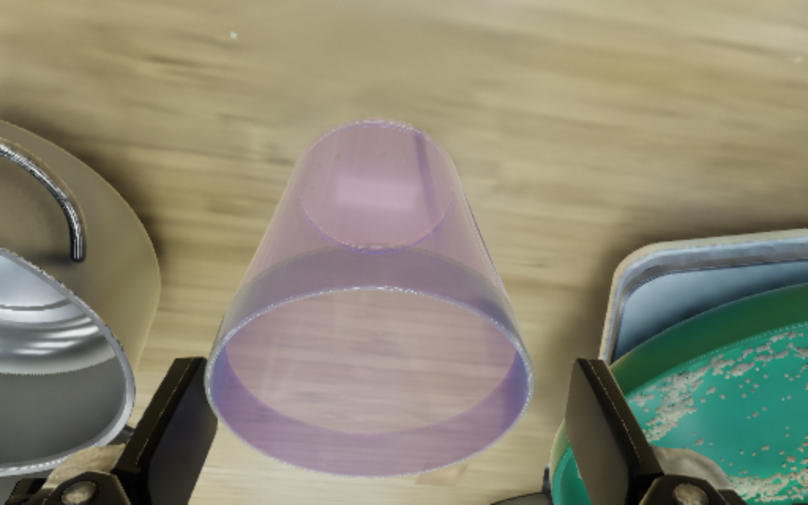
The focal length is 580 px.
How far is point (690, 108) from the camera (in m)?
0.178
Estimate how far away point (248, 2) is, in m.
0.154
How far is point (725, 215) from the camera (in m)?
0.206
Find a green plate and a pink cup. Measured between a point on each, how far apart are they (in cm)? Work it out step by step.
Green plate: at (679, 355), depth: about 18.4 cm
Pink cup: at (366, 363), depth: about 18.0 cm
Offset across the image: about 9.9 cm
Depth offset = 18.4 - 18.0 = 0.4 cm
Total distance = sqrt(offset across the image^2 + depth offset^2) = sqrt(9.9^2 + 0.4^2) = 9.9 cm
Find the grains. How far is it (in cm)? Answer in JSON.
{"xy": [677, 382], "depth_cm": 22.4}
